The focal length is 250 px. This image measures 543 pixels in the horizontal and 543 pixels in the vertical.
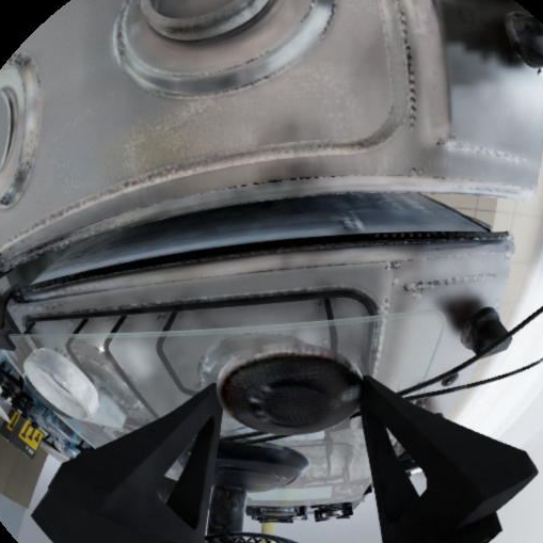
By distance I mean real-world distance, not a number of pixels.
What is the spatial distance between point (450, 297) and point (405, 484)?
0.141 metres

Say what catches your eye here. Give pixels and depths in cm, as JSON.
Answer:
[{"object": "black fan cord", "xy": [450, 372], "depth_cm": 11.2}, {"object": "burner cap", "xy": [289, 386], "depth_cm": 8.8}]

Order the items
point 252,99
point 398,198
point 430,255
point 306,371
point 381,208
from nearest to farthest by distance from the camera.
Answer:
point 306,371 < point 252,99 < point 430,255 < point 381,208 < point 398,198

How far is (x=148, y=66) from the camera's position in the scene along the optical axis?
95 mm

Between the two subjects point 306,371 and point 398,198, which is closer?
point 306,371

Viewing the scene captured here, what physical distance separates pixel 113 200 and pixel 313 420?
0.165m

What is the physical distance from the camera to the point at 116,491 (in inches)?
1.19

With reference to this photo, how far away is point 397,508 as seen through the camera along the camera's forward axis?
0.170 feet

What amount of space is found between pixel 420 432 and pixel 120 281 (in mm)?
194

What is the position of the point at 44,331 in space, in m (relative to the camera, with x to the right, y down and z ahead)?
(-0.270, 0.060, 0.210)

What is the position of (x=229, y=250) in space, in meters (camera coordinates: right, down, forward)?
(-0.027, -0.014, 0.163)

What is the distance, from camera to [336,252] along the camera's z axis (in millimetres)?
148

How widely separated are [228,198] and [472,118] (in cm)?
14.8

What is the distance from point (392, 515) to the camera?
0.050 m

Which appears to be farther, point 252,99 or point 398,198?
point 398,198

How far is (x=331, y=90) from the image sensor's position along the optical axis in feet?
0.347

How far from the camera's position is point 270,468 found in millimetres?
168

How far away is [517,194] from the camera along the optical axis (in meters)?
0.116
